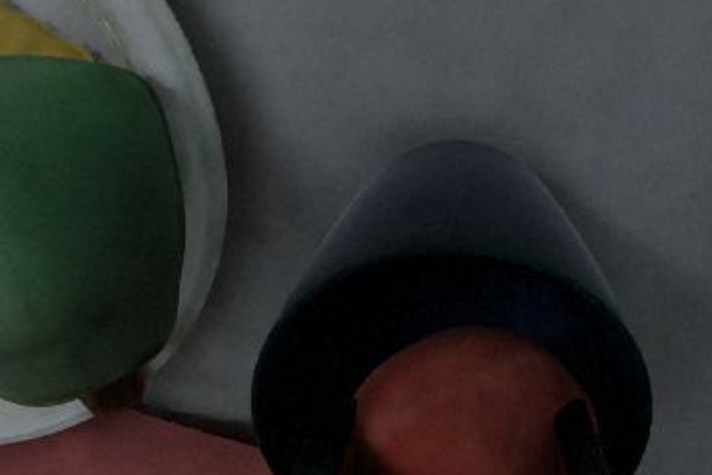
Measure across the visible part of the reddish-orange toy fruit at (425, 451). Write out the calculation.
Physical size: about 3.4 cm
Endpoints: (355, 453), (554, 450)
Size in the image = sqrt((554 - 355)^2 + (453 - 450)^2) = 199 px
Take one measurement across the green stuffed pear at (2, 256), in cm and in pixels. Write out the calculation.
Physical size: about 6.9 cm
Endpoints: (2, 56), (2, 399)
Size in the image = 399 - 56 = 343 px
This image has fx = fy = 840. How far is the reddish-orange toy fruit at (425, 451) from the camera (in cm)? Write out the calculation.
Distance from the camera = focal length * physical size / size in the image = 840 * 3.4 / 199 = 14.4 cm
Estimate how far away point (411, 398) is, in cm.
14.0
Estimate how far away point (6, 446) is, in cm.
24.9
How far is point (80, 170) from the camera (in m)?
0.157
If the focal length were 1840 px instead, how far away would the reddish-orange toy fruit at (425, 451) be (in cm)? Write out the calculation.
Distance from the camera = focal length * physical size / size in the image = 1840 * 3.4 / 199 = 31.4 cm
